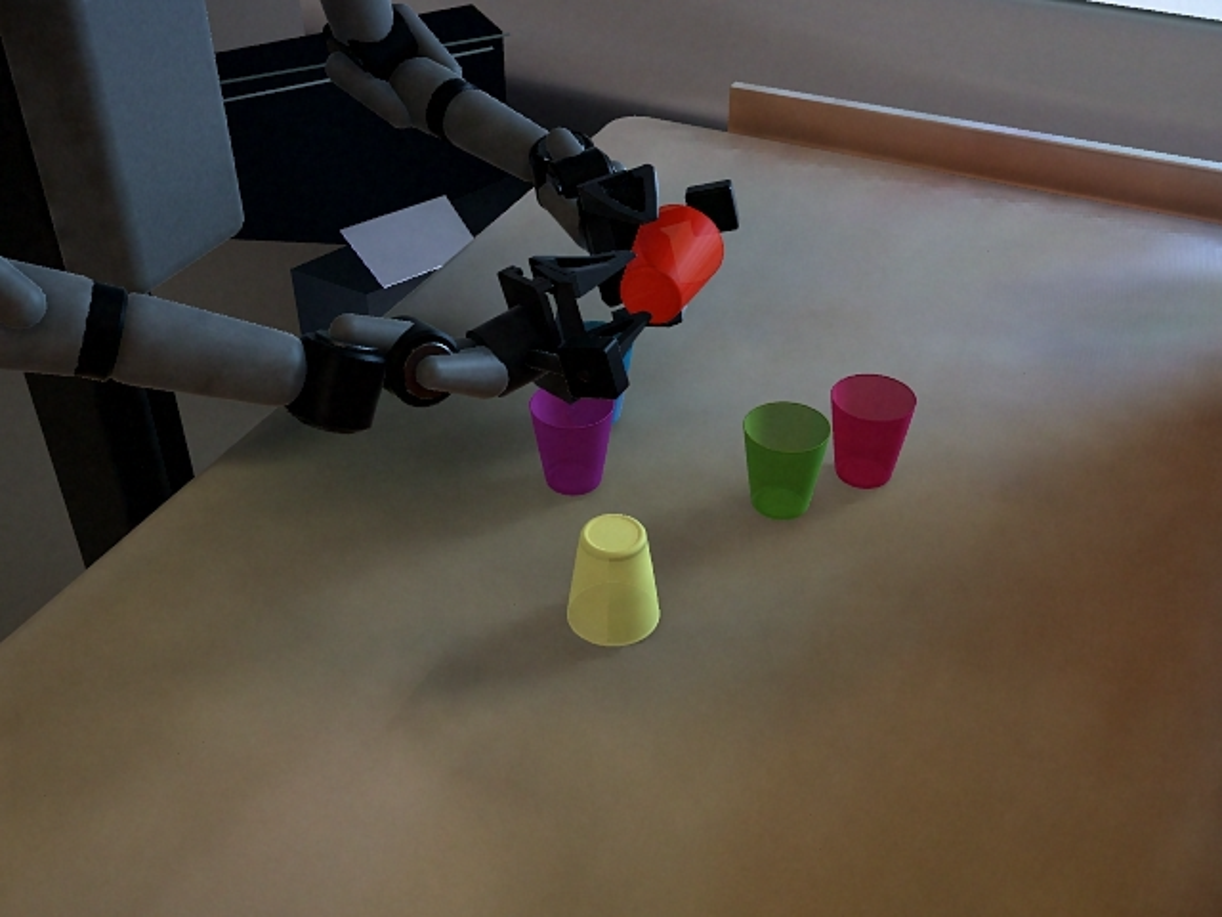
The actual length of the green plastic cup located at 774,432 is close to 106 millimetres.
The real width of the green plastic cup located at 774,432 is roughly 66 millimetres.
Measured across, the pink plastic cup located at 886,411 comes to 66 millimetres.
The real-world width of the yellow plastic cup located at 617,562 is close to 66 millimetres.
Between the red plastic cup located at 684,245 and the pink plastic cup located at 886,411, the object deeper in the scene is the pink plastic cup.
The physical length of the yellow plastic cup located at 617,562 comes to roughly 105 millimetres.
